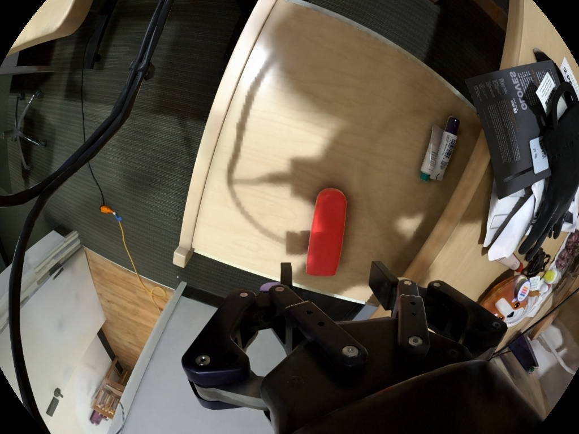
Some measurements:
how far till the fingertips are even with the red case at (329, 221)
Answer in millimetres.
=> 91 millimetres
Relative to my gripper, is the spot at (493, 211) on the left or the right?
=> right
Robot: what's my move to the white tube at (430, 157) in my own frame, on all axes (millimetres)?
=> 135 millimetres right, 96 millimetres up and 78 millimetres forward
